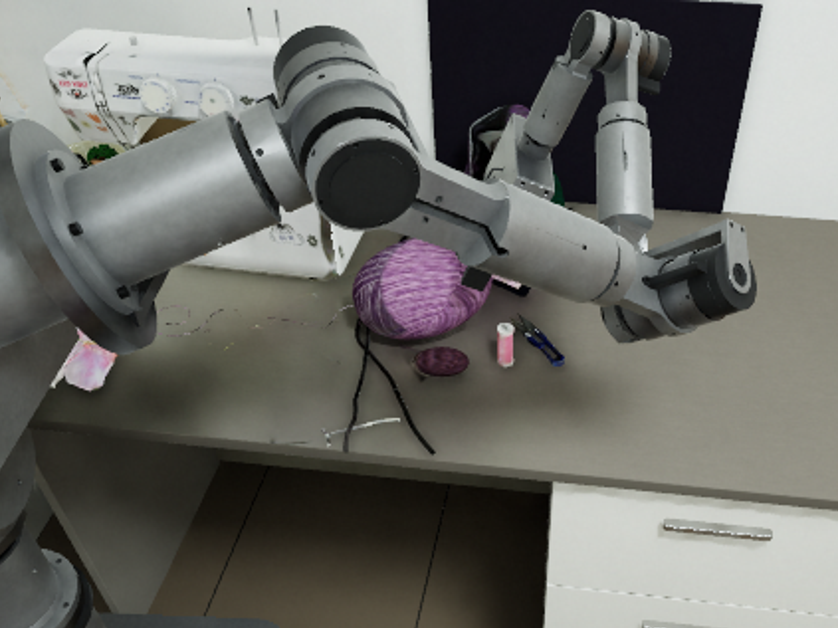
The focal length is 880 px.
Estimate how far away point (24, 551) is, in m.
0.851
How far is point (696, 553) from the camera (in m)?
1.110
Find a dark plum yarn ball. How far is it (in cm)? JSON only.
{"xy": [424, 361], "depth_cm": 110.4}
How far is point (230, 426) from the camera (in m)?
1.055
